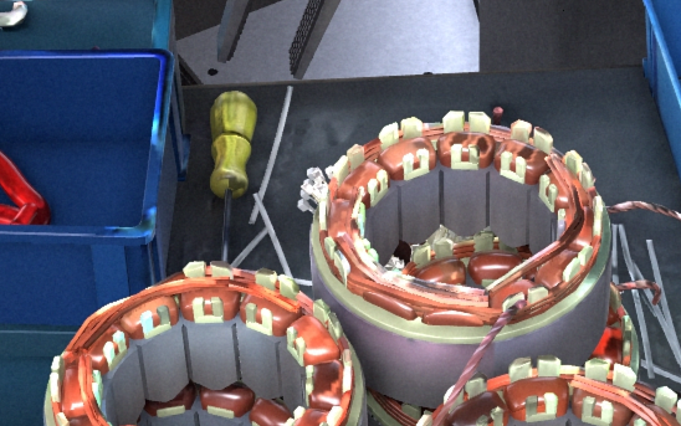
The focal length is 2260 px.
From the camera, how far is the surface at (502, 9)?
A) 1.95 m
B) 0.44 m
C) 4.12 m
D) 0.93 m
A)
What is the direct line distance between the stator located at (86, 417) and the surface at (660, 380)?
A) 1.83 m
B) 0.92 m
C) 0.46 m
C)
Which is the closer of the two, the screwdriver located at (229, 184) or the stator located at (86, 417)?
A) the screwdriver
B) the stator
B)
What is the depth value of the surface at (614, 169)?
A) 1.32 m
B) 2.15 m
A)
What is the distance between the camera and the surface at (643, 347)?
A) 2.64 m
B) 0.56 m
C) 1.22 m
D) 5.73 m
C)
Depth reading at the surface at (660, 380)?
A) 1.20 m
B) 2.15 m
A)
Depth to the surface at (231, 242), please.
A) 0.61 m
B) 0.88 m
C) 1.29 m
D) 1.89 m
C)
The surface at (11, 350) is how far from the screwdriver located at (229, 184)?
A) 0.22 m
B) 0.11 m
A)
